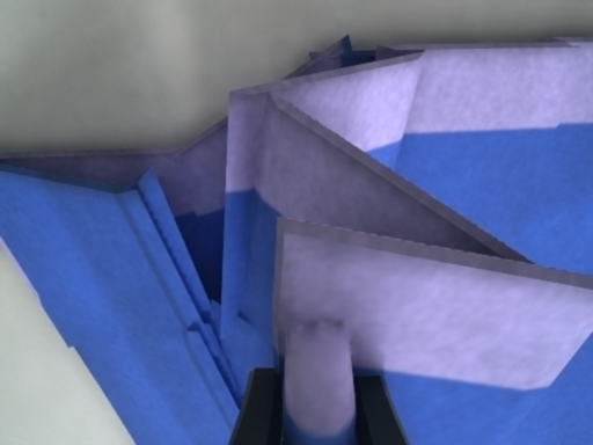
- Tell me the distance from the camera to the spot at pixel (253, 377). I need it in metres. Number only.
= 0.109
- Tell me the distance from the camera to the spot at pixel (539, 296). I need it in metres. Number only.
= 0.098
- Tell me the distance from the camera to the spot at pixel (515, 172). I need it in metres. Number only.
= 0.206
